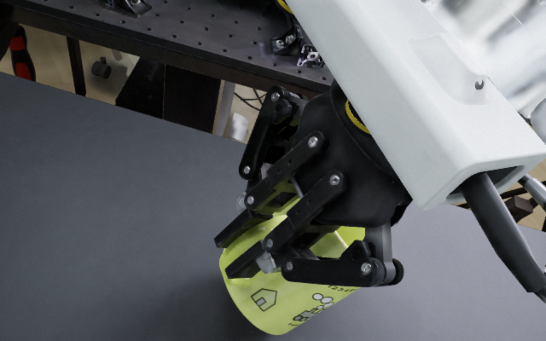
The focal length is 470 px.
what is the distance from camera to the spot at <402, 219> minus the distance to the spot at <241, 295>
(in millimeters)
162
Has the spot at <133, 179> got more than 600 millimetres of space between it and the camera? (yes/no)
No
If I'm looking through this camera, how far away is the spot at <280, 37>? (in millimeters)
563
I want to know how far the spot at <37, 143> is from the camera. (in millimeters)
459
